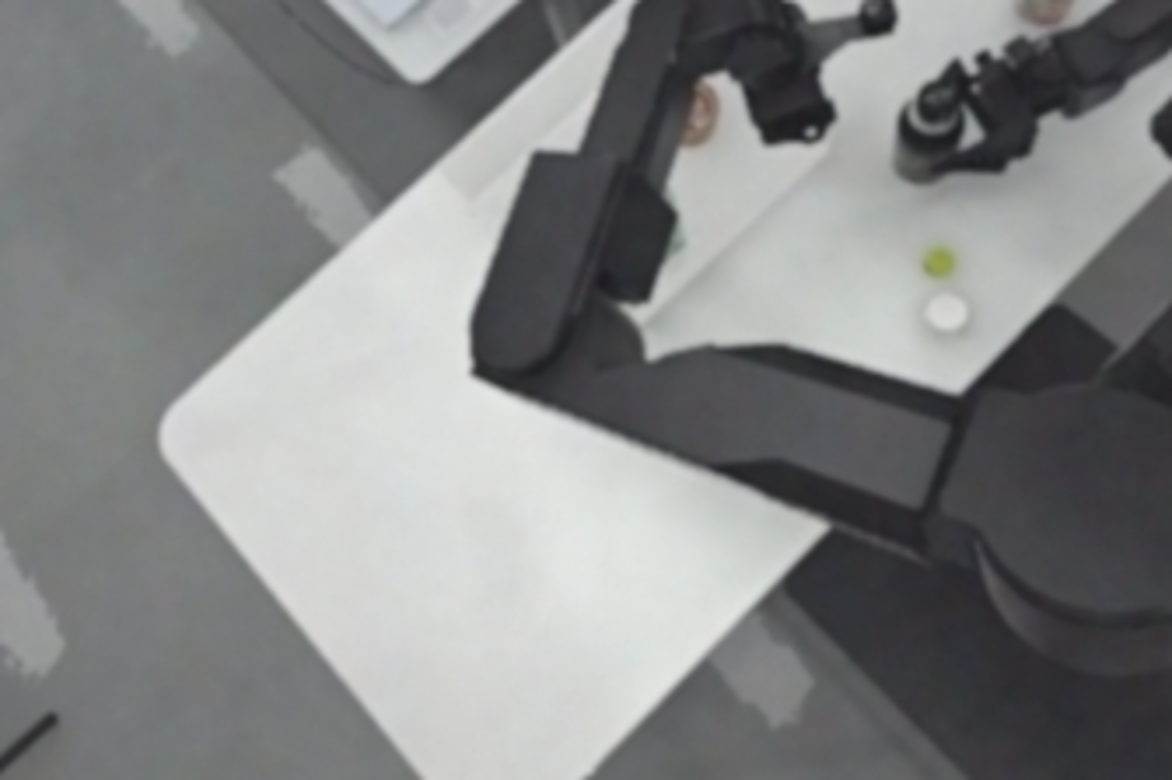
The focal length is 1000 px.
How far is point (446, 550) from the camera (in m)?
1.027
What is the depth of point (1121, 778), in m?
1.300
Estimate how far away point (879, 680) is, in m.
1.389
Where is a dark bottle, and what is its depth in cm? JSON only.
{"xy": [907, 145], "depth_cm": 96.9}
